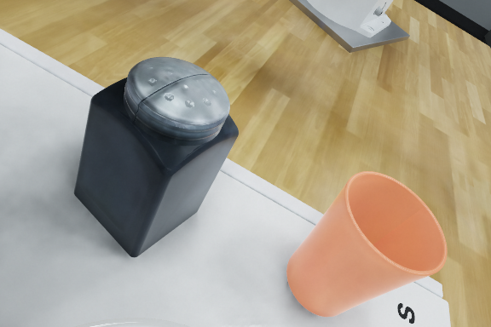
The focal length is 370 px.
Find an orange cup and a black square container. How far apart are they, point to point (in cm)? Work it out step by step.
Orange cup: pixel (361, 263), depth ≈ 11.9 cm
Black square container: pixel (172, 180), depth ≈ 10.7 cm
Gap in the image plane ≈ 6.4 cm
Depth gap = 11.9 - 10.7 = 1.2 cm
Straight-line distance = √(gap in the image plane² + depth gap²) = √(6.4² + 1.2²) = 6.5 cm
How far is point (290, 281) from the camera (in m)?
0.153
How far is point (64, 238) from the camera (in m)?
0.131
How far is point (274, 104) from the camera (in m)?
0.450
